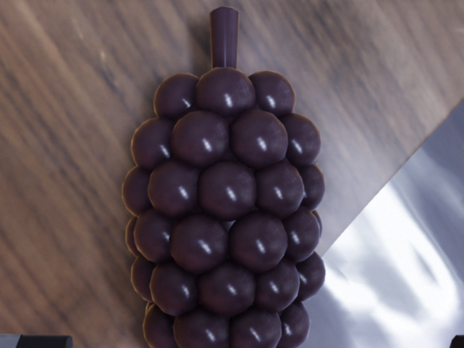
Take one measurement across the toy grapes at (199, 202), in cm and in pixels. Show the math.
Actual size ~ 5.7 cm
Edge pixels: (125, 203), (320, 202)
Apparent size = sqrt((320 - 125)**2 + (203 - 202)**2) = 195 px
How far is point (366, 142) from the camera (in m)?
0.21
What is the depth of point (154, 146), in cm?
15.9
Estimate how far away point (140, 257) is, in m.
0.17
